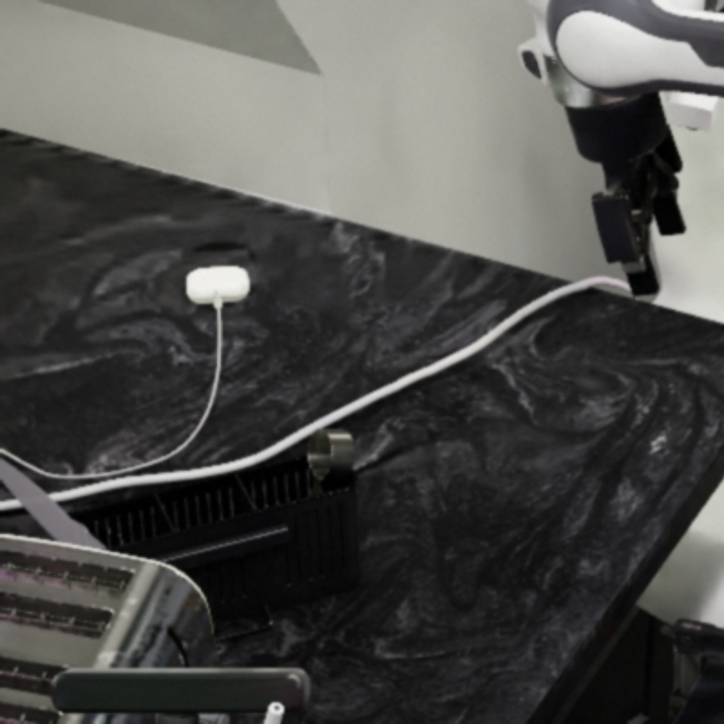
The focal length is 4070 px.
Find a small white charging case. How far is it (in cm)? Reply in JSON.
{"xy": [236, 285], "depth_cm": 383.7}
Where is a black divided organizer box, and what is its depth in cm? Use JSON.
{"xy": [265, 562], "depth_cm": 345.9}
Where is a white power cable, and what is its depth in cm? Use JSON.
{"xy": [89, 491], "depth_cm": 361.4}
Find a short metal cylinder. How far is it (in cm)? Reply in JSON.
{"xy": [332, 447], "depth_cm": 344.6}
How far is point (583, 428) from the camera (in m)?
3.697
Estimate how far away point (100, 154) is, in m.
4.050
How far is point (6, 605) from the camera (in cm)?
325.8
